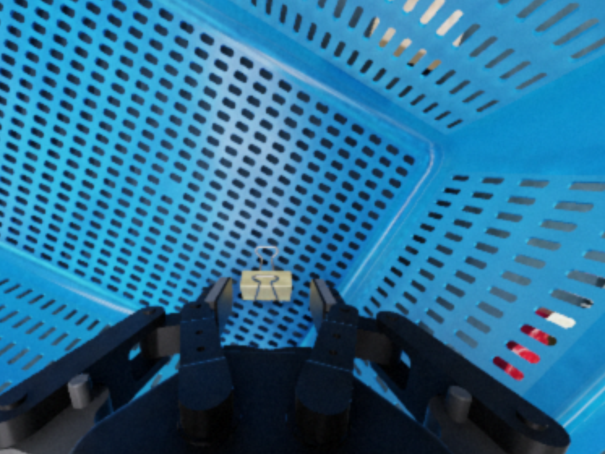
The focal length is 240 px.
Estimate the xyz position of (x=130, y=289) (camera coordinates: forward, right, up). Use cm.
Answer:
(14.8, -12.1, -4.5)

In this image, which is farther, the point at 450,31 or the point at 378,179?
the point at 378,179

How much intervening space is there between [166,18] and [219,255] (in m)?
0.133

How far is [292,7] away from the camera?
122 mm

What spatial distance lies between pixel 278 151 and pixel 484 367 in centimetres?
14.0

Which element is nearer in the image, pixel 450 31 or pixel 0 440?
pixel 0 440

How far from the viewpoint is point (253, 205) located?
15.6 centimetres

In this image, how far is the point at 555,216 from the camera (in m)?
0.106

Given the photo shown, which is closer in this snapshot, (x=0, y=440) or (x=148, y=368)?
(x=0, y=440)

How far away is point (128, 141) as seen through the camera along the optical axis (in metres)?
0.141

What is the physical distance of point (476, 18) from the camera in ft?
0.330

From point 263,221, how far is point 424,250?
9.4cm

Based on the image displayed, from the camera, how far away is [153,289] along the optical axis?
150mm

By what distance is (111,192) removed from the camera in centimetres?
14.0

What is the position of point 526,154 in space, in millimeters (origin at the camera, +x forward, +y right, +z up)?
(126, 92, 28)

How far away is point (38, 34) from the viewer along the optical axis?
12.5cm

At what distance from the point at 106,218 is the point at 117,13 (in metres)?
0.110
